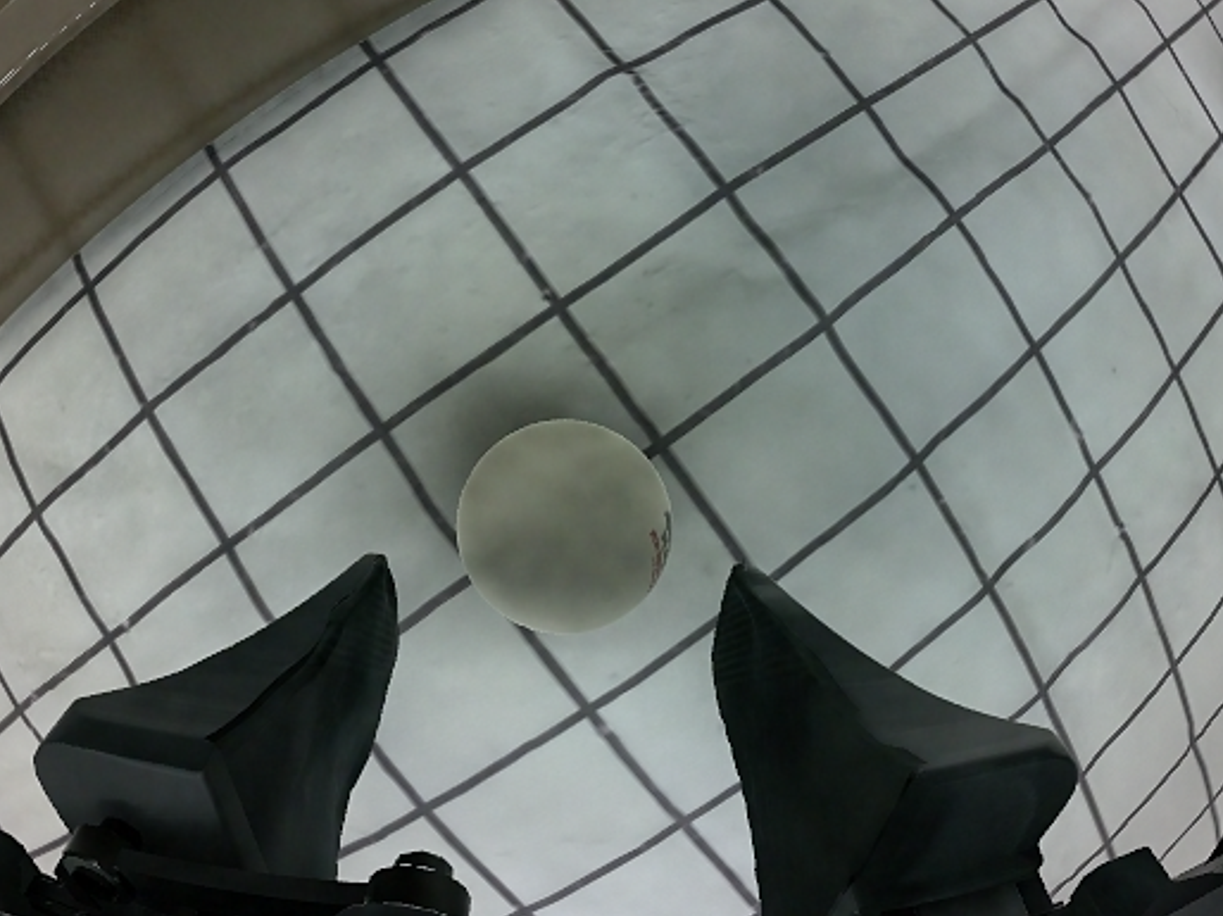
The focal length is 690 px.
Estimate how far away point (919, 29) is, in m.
0.158
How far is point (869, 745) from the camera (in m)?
0.060
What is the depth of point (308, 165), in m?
0.153
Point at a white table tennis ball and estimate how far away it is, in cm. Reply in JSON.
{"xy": [538, 496], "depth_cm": 11.0}
